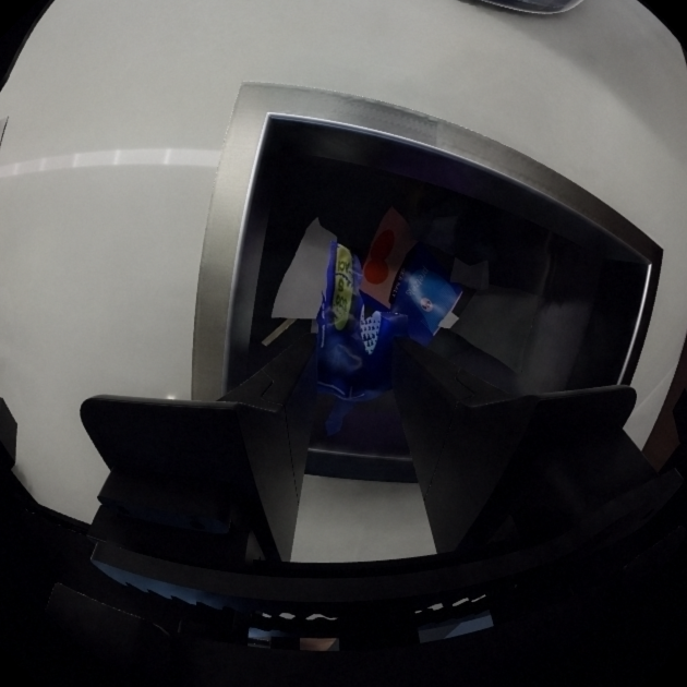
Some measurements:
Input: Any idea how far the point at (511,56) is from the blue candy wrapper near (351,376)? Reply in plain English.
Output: My estimate is 190 mm.
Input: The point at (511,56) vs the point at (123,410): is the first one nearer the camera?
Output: Nope.
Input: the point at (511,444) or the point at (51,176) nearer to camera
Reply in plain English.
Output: Closer: the point at (511,444)
